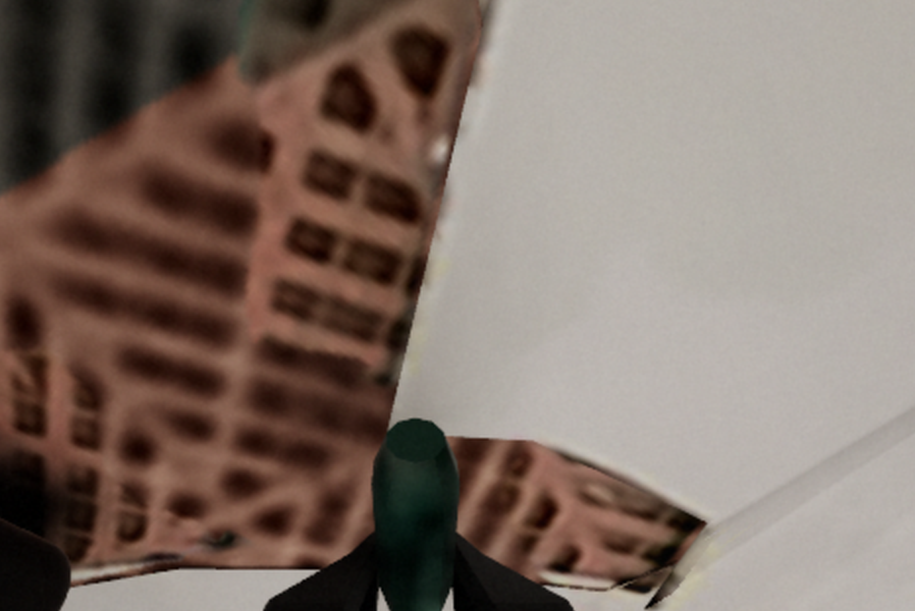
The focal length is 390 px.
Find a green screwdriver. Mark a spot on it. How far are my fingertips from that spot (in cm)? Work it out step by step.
Where the fingertips would meet: at (415, 545), depth ≈ 16.2 cm
Green screwdriver: at (411, 470), depth ≈ 11.9 cm
Ahead = object depth - fingertip depth = 11.9 - 16.2 = -4.3 cm
Right of the fingertips ≈ -0.2 cm
Down from the fingertips ≈ -5.1 cm
Straight-line distance = √(ahead² + right² + down²) = √((-4.3)² + (-0.2)² + (-5.1)²) = 6.7 cm
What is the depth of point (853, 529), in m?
0.206
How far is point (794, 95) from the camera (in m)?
0.141
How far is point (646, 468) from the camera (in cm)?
21.6
